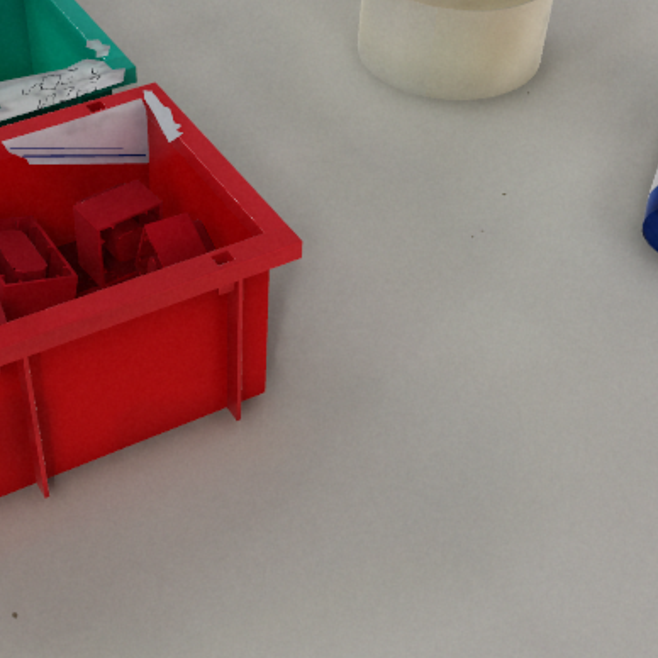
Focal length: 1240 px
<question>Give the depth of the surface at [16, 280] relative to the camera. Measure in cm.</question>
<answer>47.1 centimeters</answer>
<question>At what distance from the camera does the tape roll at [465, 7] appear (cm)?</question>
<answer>62.7 centimeters</answer>
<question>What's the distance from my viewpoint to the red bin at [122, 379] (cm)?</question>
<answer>44.6 centimeters</answer>
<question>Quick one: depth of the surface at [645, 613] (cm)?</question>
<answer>43.3 centimeters</answer>
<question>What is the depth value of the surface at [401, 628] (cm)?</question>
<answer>42.2 centimeters</answer>
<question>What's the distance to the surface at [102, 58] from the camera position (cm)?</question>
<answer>52.1 centimeters</answer>
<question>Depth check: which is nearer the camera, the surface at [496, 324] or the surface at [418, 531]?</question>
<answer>The surface at [418, 531]</answer>
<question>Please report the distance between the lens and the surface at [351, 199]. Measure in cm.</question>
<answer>59.4 centimeters</answer>
